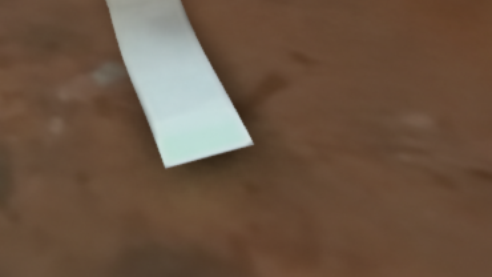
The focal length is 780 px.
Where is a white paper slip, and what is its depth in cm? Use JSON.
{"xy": [188, 117], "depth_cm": 21.0}
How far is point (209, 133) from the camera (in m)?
0.203
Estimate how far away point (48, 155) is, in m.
0.223
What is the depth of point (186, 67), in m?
0.225
